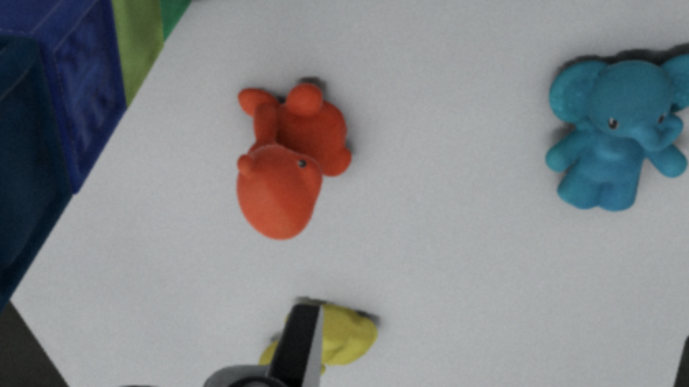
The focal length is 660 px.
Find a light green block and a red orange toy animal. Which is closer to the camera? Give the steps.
Light green block: at (136, 19), depth ≈ 25.0 cm
Red orange toy animal: at (283, 168), depth ≈ 31.8 cm
Compare the depths: 25.0 < 31.8
Closer: light green block
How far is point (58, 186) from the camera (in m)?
0.202
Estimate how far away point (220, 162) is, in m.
0.397
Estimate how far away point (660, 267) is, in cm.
44.0
